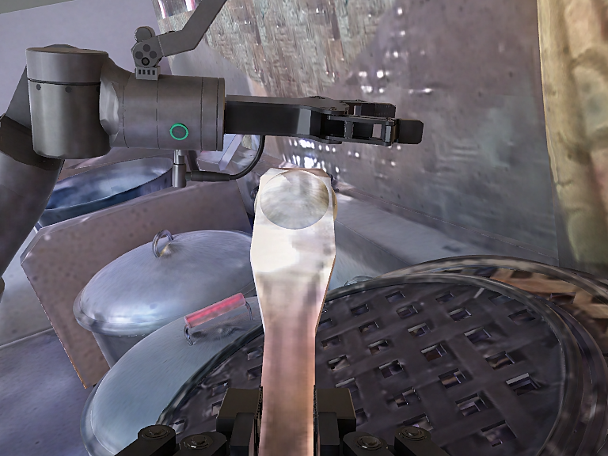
Seen from the camera, of the spatula at (298, 250) and the dark woven round tray at (537, 429) the further one is the dark woven round tray.
In camera coordinates, the spot at (390, 323) has a depth of 585 mm.
Between the spot at (188, 400) and the spatula at (298, 250), the distance is 422 mm.
Of the spot at (188, 400) and the spot at (546, 95), the one sitting further away is the spot at (546, 95).
Of the spot at (199, 412) and the spot at (438, 385), the more remote from the camera is the spot at (199, 412).
The distance between the camera and the spot at (381, 108) comes out to 533 mm.
The spot at (234, 385) lies at roughly 588 mm from the camera.
